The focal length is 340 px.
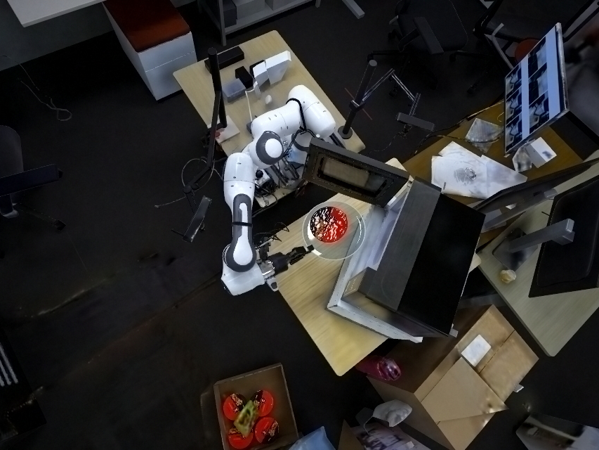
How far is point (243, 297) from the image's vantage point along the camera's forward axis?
2262 mm

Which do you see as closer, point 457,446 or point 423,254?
point 423,254

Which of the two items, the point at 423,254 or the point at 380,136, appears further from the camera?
the point at 380,136

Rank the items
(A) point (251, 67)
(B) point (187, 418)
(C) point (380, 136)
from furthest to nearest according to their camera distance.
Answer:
(C) point (380, 136) > (B) point (187, 418) > (A) point (251, 67)

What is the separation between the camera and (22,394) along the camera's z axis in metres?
1.884

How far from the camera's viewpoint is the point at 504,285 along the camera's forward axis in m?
1.680

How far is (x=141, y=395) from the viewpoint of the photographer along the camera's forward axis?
2.022m

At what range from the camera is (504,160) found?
76.32 inches

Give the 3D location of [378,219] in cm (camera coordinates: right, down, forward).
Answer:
(31.4, -2.4, 133.2)

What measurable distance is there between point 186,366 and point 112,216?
44.38 inches

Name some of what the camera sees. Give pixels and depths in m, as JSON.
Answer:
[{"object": "black monitor", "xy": [492, 206], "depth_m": 1.432}, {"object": "instant noodle bowl", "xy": [329, 219], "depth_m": 1.252}, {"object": "black microwave oven", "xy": [420, 279], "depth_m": 1.011}]

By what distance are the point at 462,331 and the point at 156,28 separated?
253.1 centimetres

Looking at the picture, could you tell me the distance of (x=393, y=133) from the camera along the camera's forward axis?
2.806 metres

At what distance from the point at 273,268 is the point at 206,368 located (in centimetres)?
126.5

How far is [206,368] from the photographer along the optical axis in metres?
2.104

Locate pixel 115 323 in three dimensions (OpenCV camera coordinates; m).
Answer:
(-1.148, 0.616, 2.126)

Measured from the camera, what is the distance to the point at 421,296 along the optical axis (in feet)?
3.263

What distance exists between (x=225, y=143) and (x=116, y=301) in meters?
1.263
